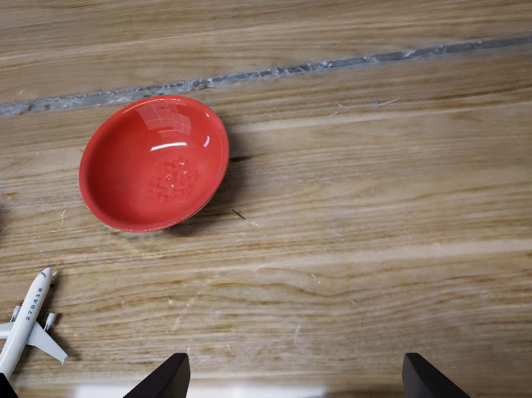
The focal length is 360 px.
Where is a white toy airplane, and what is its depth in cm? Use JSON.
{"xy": [22, 316], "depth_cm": 36.7}
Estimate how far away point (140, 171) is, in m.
0.428
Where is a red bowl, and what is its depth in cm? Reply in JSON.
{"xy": [143, 157], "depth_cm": 43.1}
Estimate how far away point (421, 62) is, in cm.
45.1
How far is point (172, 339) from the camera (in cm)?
36.5
